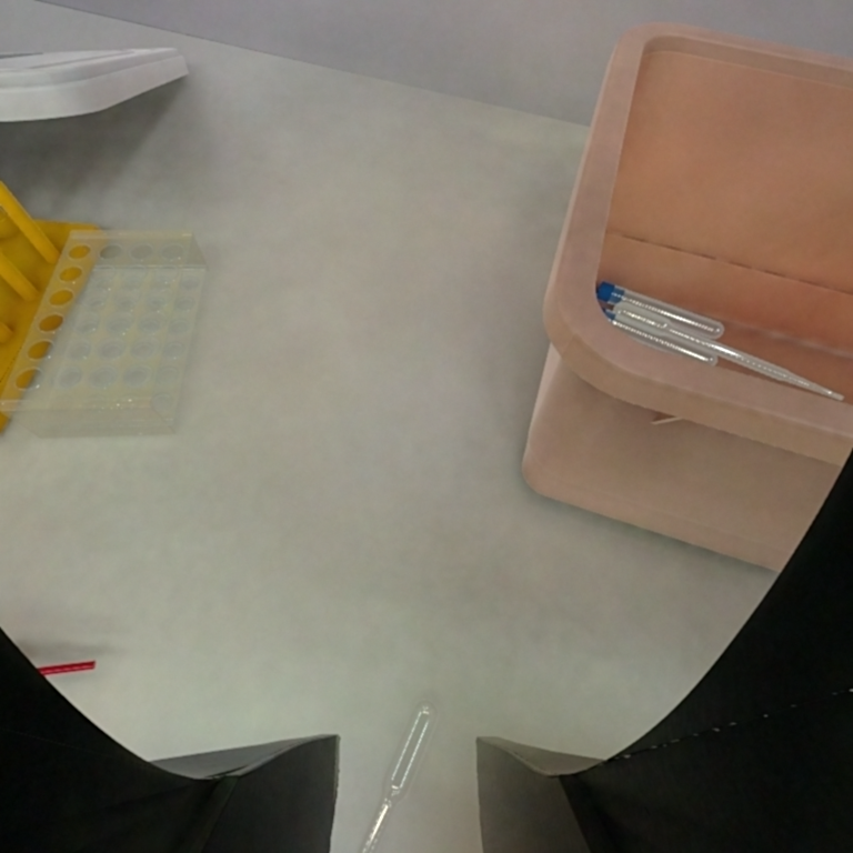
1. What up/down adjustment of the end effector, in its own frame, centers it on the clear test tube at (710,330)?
up by 82 millimeters
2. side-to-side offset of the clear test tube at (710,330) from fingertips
right by 190 millimeters
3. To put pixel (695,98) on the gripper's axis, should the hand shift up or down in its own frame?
up
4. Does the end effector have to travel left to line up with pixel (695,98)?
no
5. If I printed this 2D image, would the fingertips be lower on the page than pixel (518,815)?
no
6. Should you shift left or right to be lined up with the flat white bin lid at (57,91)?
left
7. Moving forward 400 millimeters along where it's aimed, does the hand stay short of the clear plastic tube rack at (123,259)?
no
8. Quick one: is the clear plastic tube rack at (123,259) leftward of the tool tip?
yes
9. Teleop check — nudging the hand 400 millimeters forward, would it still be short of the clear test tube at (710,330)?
no
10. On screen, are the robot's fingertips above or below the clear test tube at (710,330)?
below
